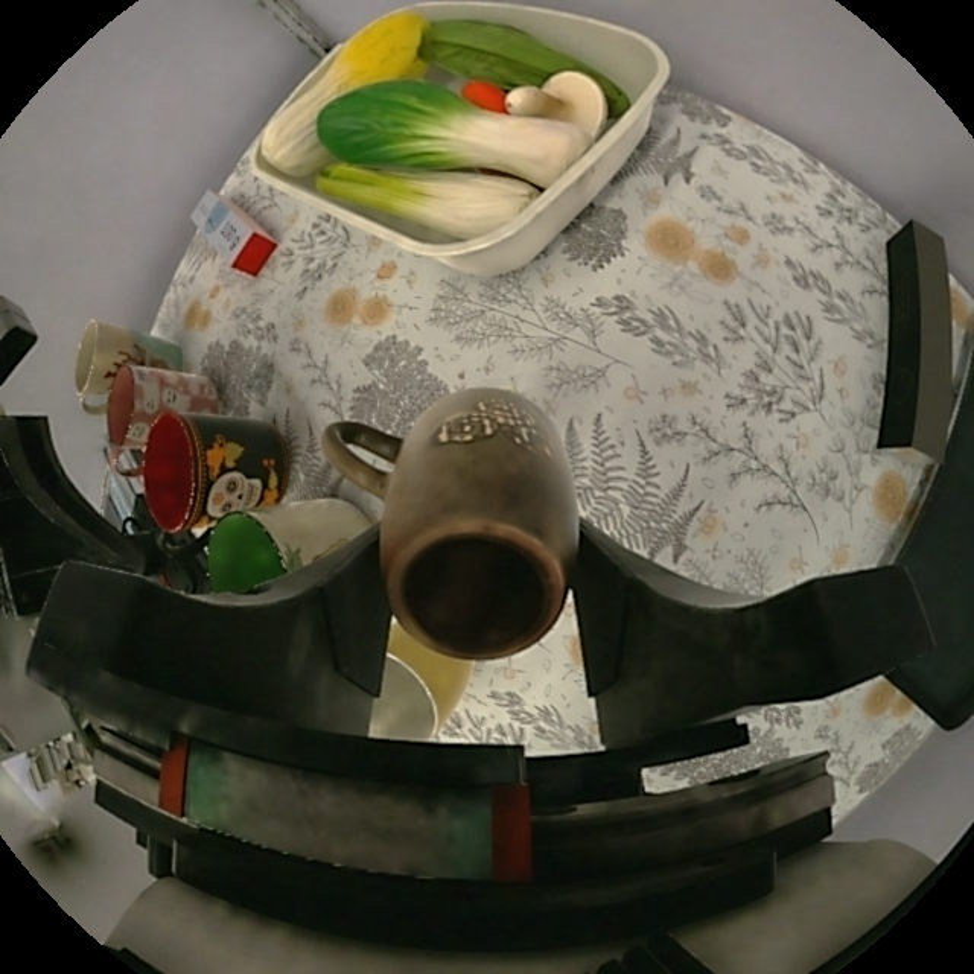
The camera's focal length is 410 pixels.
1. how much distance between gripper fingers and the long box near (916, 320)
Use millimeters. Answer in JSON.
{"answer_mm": 330}
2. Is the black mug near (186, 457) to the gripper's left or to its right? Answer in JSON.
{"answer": "left"}
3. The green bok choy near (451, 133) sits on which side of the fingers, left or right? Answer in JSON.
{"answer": "left"}
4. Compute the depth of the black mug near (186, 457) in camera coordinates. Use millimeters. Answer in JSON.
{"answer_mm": 339}
